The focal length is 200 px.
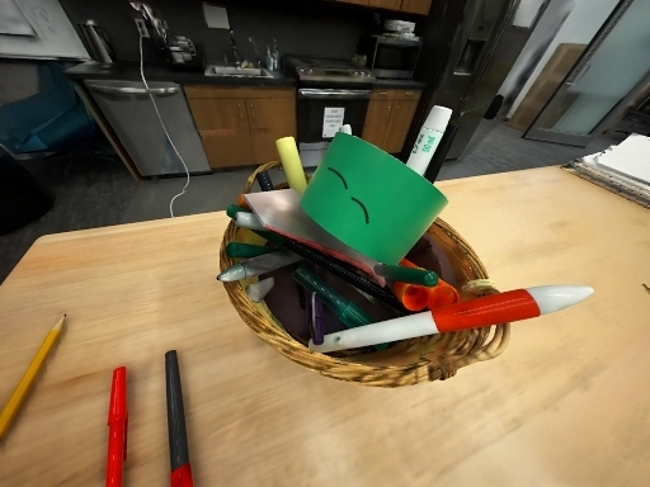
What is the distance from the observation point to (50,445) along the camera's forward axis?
146 mm

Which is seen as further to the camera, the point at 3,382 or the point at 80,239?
the point at 80,239

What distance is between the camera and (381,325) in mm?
110

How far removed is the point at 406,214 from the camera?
0.103 m

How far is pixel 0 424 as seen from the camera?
5.76 inches

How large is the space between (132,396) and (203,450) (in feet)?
0.252

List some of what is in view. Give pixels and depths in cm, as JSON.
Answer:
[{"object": "white tube", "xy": [422, 150], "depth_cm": 15.0}, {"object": "gray pen", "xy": [271, 263], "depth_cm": 12.5}, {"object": "black marker", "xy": [178, 458], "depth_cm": 13.9}, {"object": "green tape roll", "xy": [364, 176], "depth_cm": 9.9}]

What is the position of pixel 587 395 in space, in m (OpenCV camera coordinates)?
(0.252, 0.146, 0.194)

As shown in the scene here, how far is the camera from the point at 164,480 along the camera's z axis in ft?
0.459

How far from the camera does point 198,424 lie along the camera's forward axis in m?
0.160

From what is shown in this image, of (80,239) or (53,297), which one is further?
(80,239)

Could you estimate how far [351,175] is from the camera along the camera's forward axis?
102 millimetres

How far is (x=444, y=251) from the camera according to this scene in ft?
0.543

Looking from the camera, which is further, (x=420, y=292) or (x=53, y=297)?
(x=53, y=297)

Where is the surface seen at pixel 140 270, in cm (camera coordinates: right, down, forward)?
(-22.5, 3.3, 24.6)

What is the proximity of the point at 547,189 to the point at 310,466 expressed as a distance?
26.76 inches

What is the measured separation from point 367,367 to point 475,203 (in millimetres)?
442

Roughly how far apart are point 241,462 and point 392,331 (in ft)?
0.510
